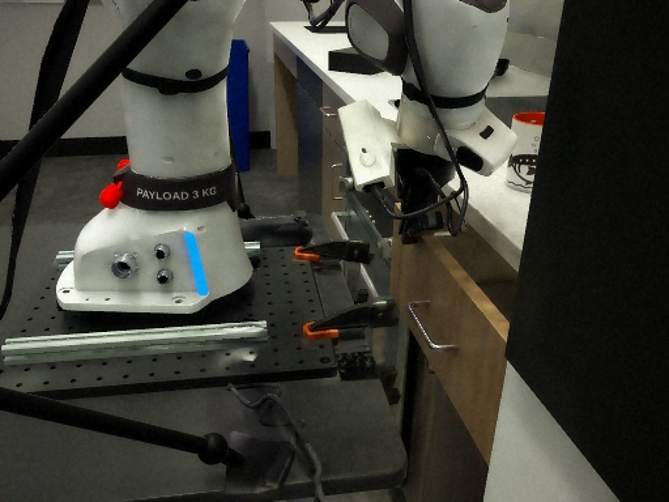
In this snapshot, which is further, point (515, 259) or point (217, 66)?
point (515, 259)

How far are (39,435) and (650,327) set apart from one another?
0.520m

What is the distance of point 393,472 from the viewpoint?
0.519 m

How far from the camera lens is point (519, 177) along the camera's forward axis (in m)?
0.843

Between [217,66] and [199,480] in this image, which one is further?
[217,66]

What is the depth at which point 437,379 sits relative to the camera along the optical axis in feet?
3.440

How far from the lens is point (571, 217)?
0.960 ft

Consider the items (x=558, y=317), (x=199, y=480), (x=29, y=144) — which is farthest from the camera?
(x=199, y=480)

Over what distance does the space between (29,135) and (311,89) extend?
190.6cm

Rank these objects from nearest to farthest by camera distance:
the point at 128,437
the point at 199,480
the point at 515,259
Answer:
1. the point at 128,437
2. the point at 199,480
3. the point at 515,259

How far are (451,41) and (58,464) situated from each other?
51.0 cm

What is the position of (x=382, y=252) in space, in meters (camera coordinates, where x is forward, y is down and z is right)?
(1.158, 0.004, 0.091)

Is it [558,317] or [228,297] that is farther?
[228,297]

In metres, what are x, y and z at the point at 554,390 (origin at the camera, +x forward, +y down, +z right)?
(0.319, 0.073, 0.116)

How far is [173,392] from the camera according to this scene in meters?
0.610

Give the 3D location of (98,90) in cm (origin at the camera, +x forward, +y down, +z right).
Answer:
(34.0, -9.0, -13.2)

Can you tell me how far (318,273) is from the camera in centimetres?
84.8

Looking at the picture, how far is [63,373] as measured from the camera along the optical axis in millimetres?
616

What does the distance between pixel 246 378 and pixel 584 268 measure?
0.413 meters

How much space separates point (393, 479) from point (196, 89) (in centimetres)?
40.6

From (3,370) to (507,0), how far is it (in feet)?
2.003

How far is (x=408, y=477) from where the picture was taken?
1280mm

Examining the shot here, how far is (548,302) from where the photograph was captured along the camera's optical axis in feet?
1.047
